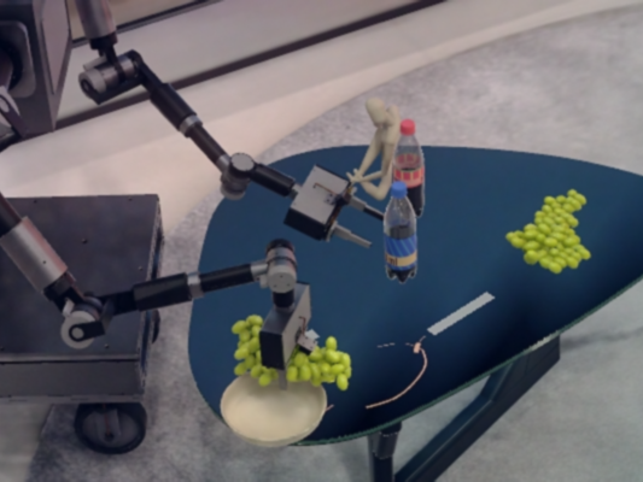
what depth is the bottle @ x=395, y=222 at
3.77 metres

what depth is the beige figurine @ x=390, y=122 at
4.01 metres

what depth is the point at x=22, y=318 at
3.85 metres

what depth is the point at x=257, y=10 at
5.10 metres

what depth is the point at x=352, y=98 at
5.06 metres

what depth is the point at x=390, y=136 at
4.00 metres

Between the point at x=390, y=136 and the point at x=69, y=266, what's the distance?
0.72 metres

